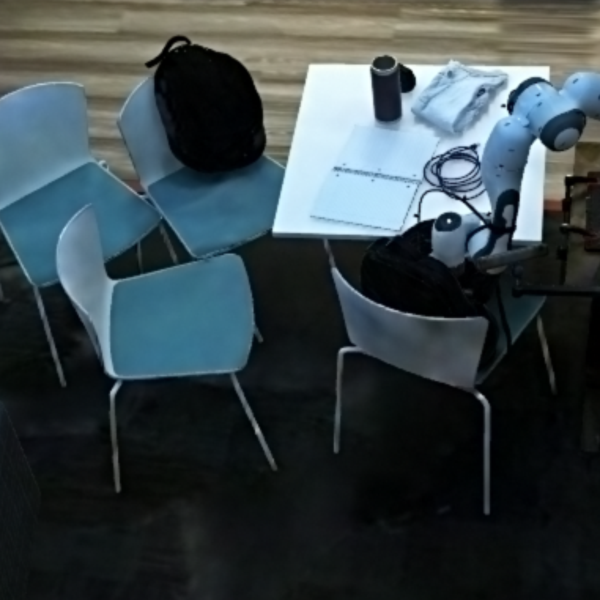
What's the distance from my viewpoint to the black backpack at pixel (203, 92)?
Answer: 4.47 m.
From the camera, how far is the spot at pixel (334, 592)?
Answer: 4.10 m.
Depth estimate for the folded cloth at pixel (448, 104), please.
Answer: 4.27 m.
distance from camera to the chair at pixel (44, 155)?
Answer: 4.70 m.
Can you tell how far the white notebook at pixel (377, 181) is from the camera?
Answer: 4.16 m.
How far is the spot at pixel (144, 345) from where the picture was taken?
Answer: 4.22 m.
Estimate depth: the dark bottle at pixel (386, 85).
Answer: 4.21 m.
